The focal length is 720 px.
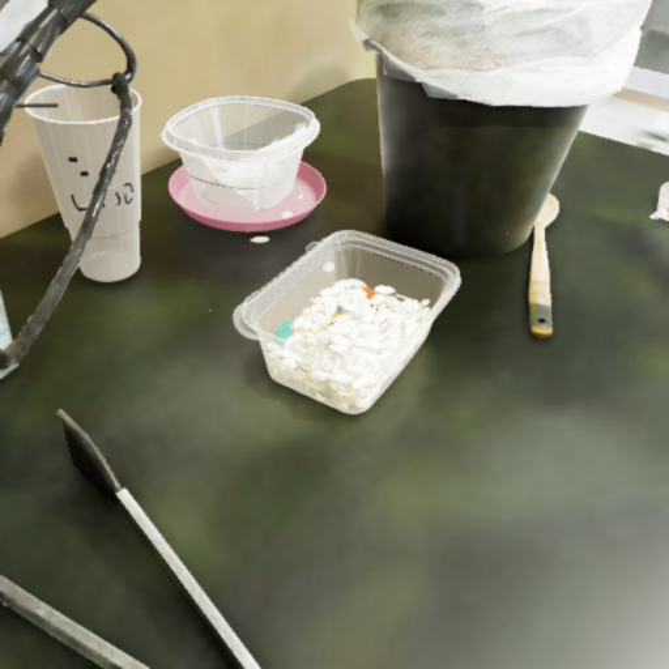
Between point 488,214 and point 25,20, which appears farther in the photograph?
point 488,214

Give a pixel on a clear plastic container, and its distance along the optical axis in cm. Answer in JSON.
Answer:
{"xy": [228, 169], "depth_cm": 77.7}

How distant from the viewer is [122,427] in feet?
1.847

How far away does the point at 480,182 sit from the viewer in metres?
0.720

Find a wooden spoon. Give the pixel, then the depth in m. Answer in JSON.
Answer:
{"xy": [536, 302], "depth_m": 0.721}

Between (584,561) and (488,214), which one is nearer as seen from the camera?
(584,561)

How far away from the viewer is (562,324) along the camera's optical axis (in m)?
0.706

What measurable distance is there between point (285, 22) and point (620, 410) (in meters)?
0.725

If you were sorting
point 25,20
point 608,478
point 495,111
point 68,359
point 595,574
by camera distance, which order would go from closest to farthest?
point 25,20 < point 595,574 < point 608,478 < point 68,359 < point 495,111

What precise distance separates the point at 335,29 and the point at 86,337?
2.355ft

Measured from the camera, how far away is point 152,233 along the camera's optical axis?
79.5 centimetres

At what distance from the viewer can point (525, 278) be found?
2.517 feet

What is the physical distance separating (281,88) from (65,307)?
551mm

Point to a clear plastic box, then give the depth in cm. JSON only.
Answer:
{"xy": [259, 306], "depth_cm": 59.7}

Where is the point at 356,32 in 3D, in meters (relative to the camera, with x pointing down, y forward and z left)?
(-0.295, 0.701, -0.021)

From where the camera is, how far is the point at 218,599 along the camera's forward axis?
0.453m

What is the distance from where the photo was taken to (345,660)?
1.399ft

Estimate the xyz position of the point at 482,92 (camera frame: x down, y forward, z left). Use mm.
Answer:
(-214, 633, -131)

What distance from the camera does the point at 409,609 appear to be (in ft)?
1.493

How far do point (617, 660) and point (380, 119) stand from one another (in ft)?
1.819
